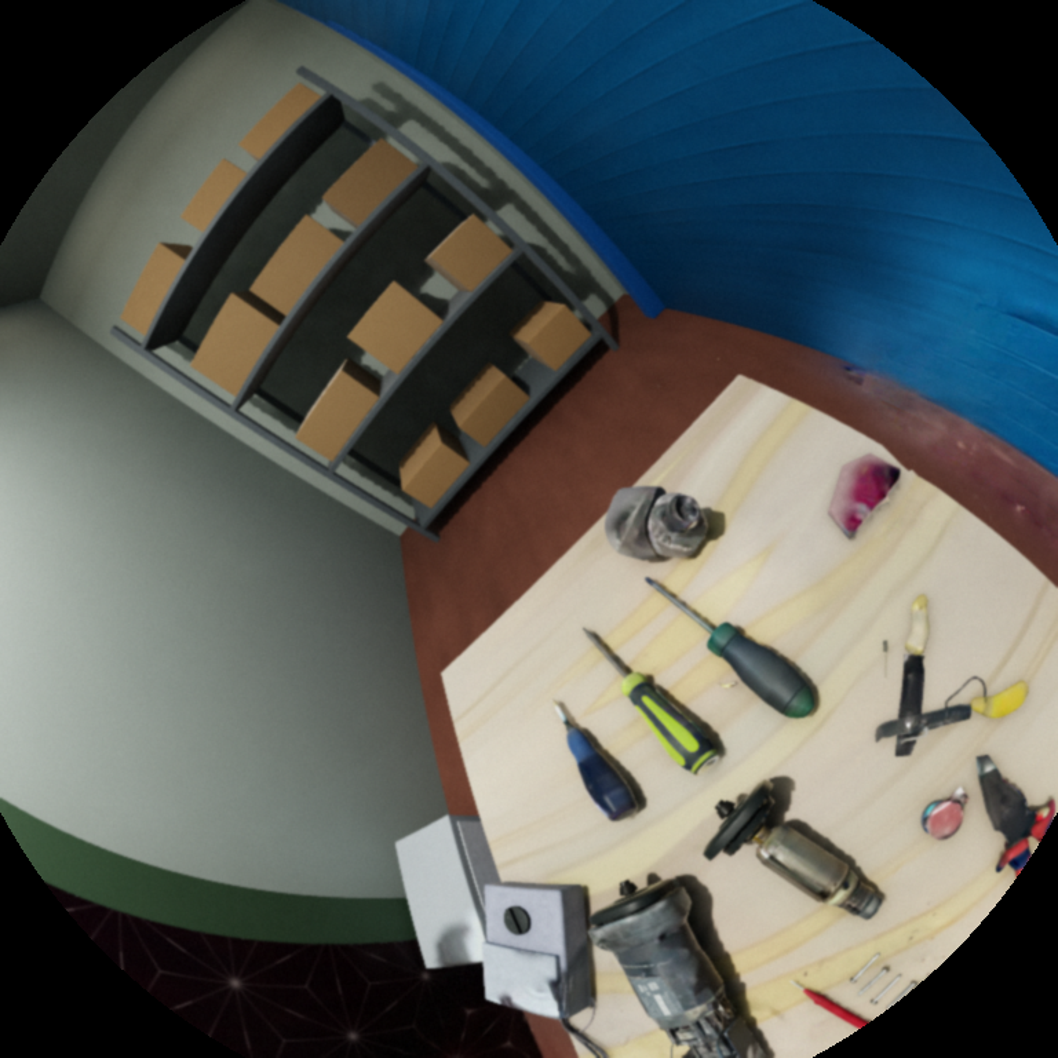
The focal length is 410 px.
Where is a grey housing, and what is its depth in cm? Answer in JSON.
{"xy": [635, 514], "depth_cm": 40.8}
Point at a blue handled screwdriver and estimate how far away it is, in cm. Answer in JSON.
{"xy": [590, 765], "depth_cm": 34.5}
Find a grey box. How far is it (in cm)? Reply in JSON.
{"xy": [526, 915], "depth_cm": 27.6}
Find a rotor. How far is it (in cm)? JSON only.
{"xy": [827, 876], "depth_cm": 15.8}
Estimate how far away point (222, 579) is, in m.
1.088
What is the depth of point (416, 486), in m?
1.778
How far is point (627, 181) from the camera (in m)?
0.890
